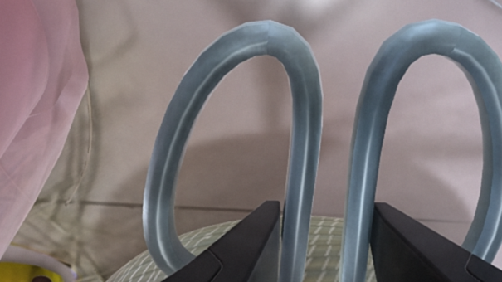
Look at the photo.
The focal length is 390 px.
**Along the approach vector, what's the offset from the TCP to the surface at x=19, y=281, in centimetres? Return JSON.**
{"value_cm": 19.1}

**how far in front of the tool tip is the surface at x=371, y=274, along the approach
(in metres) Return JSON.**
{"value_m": 0.082}

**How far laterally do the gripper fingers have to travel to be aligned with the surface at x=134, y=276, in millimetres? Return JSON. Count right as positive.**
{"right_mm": -105}

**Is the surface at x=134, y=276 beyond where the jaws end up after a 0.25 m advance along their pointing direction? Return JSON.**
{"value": false}

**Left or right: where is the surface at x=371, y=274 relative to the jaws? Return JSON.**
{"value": "right"}

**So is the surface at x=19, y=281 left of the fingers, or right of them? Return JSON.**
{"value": "left"}

